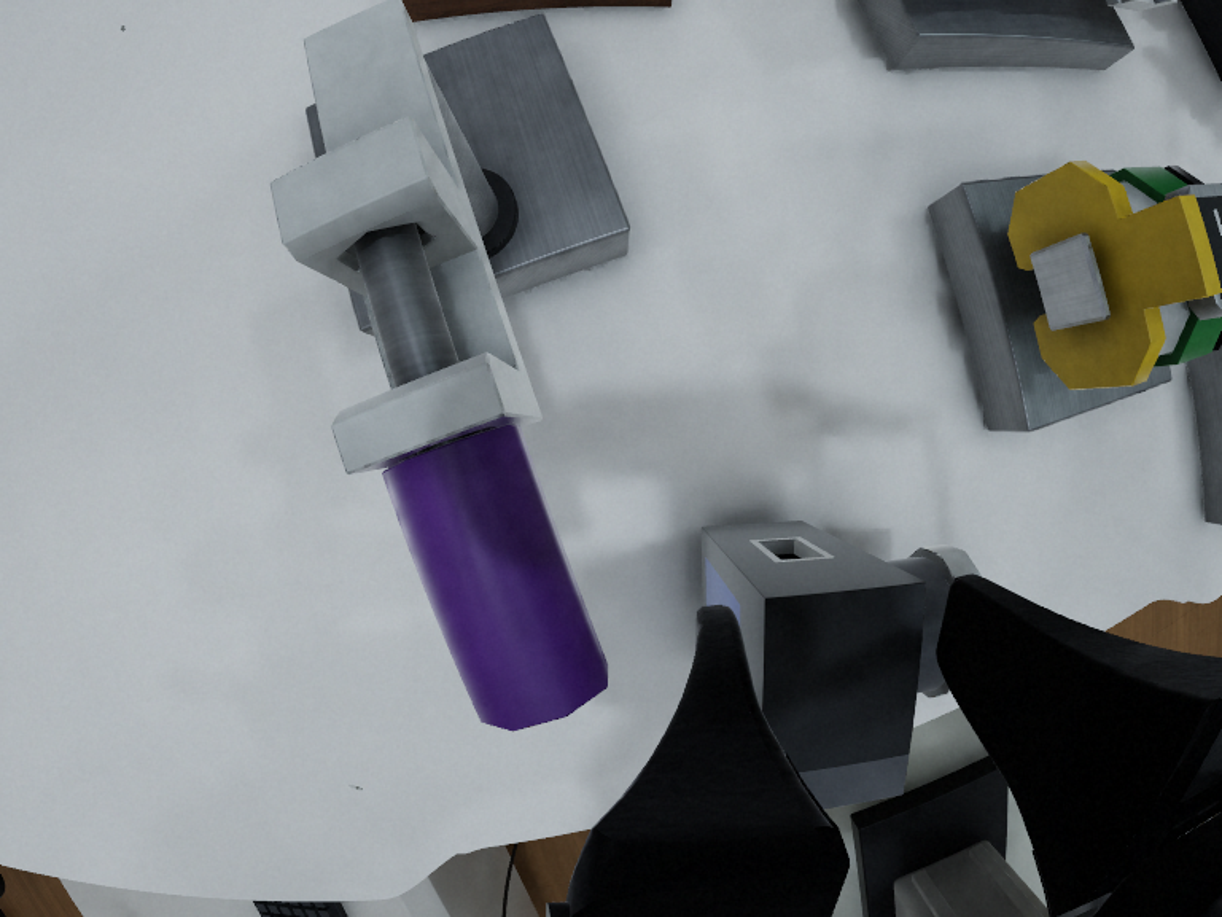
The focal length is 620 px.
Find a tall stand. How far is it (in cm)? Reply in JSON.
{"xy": [484, 136], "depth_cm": 16.4}
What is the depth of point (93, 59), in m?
0.188
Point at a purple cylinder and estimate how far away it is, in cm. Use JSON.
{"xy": [473, 546], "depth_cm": 6.2}
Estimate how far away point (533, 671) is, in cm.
6.3
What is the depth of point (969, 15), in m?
0.160
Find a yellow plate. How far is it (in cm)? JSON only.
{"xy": [1060, 202], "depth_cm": 12.1}
